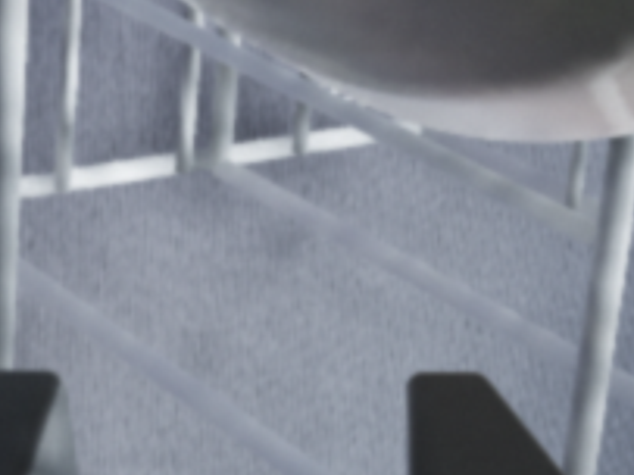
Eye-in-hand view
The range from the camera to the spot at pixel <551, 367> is 35 cm.
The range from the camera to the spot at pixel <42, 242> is 29 cm.
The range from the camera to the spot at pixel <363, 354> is 33 cm.
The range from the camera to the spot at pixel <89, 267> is 29 cm.
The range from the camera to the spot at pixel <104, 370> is 30 cm.
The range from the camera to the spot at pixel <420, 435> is 11 cm.
